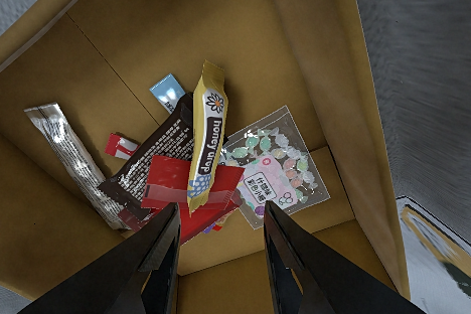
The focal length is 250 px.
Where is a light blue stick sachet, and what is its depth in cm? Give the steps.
Position in the image: (165, 90)
Endpoints: (160, 81), (177, 102)
Apparent span = sqrt((177 - 160)^2 + (102 - 81)^2) = 27 px
True span ≈ 2.0 cm
Distance from the camera = focal length * true span / apparent span = 250 * 2.0 / 27 = 18.5 cm
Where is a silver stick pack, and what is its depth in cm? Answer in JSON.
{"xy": [67, 140], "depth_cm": 21.3}
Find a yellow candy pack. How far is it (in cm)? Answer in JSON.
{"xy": [215, 97], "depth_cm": 17.4}
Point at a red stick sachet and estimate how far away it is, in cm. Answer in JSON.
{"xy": [124, 148], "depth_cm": 22.7}
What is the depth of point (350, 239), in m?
0.286
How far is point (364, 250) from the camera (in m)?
0.271
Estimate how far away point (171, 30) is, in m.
0.178
